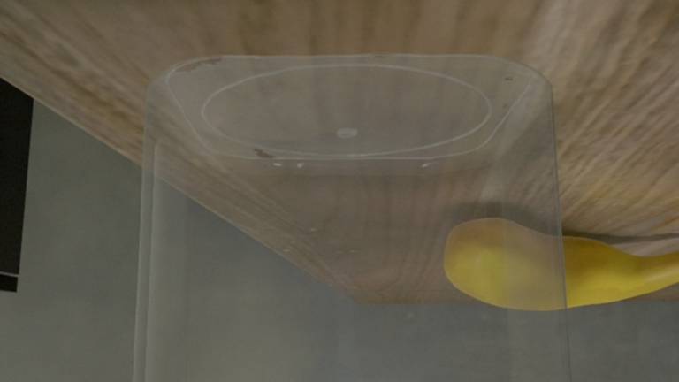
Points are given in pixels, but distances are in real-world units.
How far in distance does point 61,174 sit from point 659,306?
82.2cm

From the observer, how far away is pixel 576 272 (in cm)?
34.5

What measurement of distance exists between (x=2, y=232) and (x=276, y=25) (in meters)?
0.48

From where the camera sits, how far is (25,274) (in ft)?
3.29

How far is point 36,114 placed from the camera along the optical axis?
1.04 m

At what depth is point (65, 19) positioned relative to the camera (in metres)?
0.12

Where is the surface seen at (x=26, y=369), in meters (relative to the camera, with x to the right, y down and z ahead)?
(-0.421, 0.239, 0.978)

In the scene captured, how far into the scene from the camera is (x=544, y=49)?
13.8 centimetres

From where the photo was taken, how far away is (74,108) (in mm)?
169

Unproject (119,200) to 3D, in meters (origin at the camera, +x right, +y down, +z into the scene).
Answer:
(-0.305, 0.013, 1.010)

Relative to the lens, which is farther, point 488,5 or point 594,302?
point 594,302

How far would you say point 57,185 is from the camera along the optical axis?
1.02m

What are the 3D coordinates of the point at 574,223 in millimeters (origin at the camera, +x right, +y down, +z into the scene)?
(108, 15, 334)

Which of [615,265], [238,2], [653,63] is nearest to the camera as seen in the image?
[238,2]

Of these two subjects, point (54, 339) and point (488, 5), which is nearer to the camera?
point (488, 5)

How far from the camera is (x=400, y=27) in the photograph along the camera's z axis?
0.420ft

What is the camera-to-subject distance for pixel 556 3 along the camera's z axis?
4.69 inches

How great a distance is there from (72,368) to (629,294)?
0.81 metres

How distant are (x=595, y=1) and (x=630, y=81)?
42 millimetres

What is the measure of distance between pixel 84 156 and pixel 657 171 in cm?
91.7

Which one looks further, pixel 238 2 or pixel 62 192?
pixel 62 192

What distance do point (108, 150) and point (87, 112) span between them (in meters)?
0.89

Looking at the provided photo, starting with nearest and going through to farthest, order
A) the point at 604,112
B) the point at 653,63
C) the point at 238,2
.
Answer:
the point at 238,2 < the point at 653,63 < the point at 604,112
